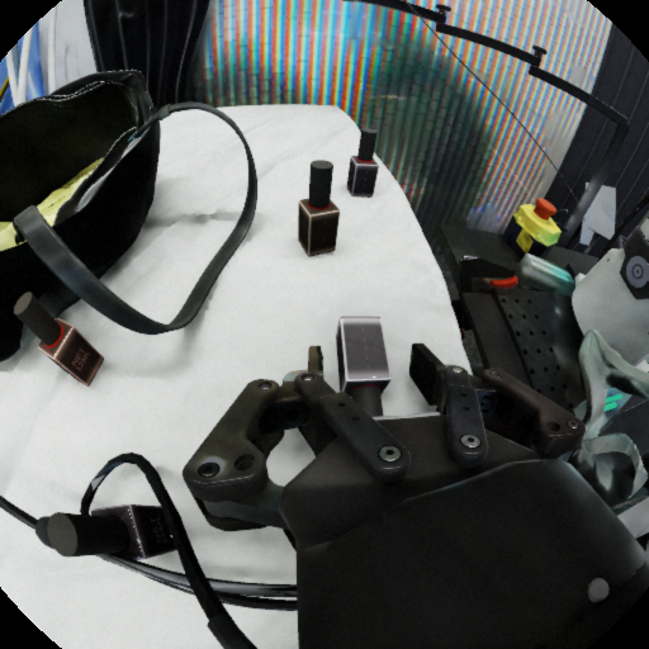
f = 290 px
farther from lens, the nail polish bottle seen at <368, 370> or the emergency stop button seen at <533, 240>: emergency stop button
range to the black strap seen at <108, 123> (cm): 20.9
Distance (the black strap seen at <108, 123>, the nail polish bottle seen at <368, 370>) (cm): 38.3
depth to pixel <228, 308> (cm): 20.6
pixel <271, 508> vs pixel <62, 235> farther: pixel <62, 235>
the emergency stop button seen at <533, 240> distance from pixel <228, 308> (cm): 46.9
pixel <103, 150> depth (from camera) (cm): 24.8
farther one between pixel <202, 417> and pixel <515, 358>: pixel <515, 358>
